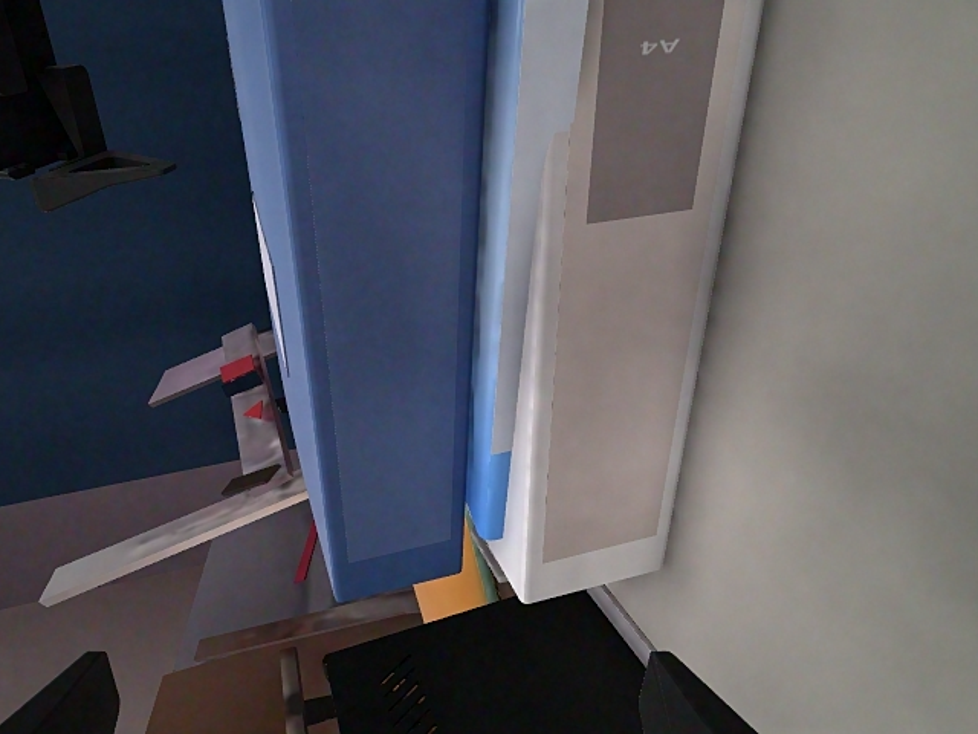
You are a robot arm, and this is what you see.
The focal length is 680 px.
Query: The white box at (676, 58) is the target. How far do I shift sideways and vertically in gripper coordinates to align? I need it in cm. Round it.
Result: 8 cm right, then 9 cm up
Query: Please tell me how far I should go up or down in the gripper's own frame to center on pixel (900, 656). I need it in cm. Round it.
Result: 5 cm down
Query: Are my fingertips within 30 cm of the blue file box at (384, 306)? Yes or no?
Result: yes
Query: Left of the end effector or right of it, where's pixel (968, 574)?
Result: right
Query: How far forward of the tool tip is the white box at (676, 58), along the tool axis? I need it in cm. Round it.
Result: roughly 12 cm
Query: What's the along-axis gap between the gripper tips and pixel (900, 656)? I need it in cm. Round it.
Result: roughly 4 cm
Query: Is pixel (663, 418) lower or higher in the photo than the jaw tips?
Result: higher
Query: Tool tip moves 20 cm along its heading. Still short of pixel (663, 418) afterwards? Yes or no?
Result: no
